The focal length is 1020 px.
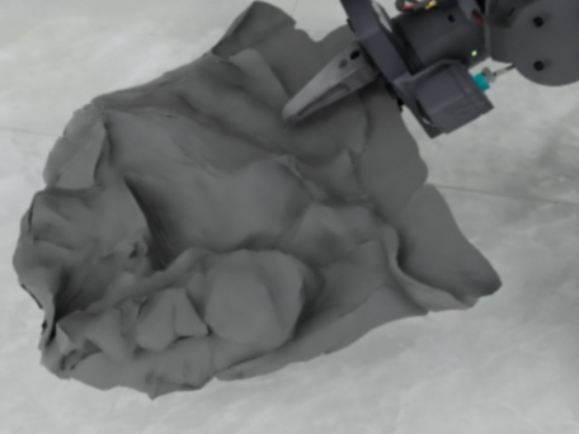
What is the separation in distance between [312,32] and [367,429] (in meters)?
0.510

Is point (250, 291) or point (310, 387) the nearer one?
point (250, 291)

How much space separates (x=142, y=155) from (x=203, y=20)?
1.787ft

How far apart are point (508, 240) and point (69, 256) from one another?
1.415 feet

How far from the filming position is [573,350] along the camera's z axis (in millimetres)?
856

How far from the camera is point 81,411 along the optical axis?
0.834 metres

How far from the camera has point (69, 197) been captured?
688 mm

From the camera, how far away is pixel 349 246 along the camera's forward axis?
2.010 feet

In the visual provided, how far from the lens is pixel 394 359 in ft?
2.810

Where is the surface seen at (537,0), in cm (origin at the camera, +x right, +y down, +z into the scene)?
(13.6, -11.8, 55.9)

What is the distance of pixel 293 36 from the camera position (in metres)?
0.781

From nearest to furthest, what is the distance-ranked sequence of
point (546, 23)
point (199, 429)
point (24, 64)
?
point (546, 23) → point (199, 429) → point (24, 64)

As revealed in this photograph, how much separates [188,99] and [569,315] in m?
0.385

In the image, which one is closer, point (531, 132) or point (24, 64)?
point (531, 132)

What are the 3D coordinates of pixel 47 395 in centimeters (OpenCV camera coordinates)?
(-19.9, 14.7, 84.6)

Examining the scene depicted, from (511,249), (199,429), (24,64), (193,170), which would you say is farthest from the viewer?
(24,64)

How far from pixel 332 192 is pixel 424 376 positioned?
0.850 feet

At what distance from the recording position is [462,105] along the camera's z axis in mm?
622

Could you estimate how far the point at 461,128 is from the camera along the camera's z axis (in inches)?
40.96

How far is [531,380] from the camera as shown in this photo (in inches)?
33.00

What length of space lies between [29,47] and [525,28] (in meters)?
0.730

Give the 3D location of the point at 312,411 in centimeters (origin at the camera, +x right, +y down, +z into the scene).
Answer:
(1.9, 15.7, 82.6)

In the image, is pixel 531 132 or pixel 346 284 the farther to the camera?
pixel 531 132
